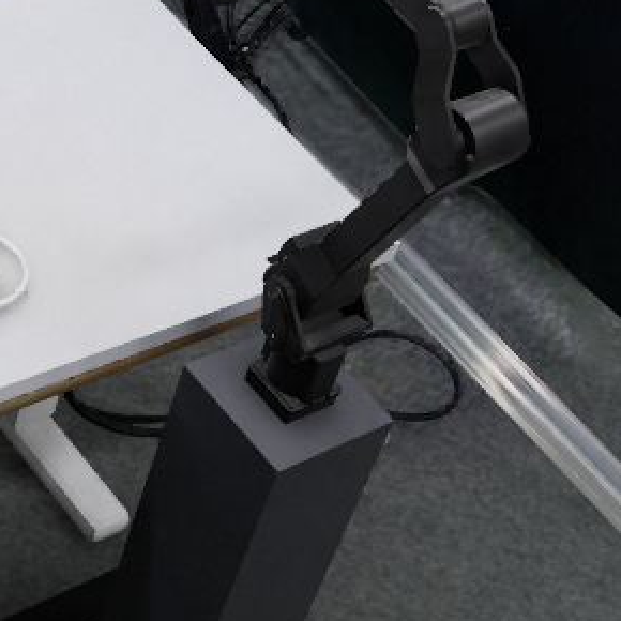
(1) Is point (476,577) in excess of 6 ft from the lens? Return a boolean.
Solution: true
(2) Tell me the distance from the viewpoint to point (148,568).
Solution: 6.2 ft
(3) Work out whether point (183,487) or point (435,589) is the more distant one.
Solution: point (435,589)
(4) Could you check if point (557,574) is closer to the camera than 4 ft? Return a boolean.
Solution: false
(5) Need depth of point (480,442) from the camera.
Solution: 8.8 ft
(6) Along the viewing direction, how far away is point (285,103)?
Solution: 10.2 ft
